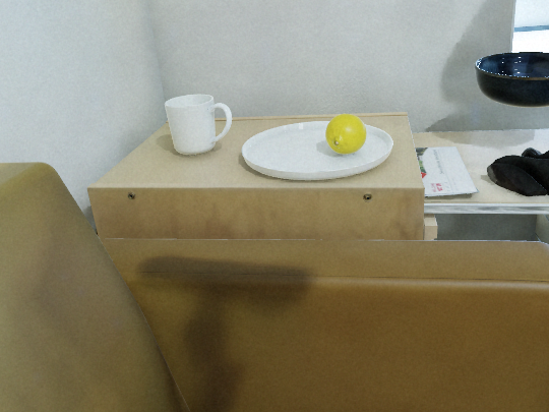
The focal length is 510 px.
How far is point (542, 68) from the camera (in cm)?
95.5
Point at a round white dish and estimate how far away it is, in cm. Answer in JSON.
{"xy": [284, 153], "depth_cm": 92.0}
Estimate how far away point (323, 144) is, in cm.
94.0
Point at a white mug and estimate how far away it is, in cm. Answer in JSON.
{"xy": [183, 110], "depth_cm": 91.9}
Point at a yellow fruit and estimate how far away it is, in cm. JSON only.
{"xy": [346, 140], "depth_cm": 85.1}
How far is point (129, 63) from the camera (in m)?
1.12
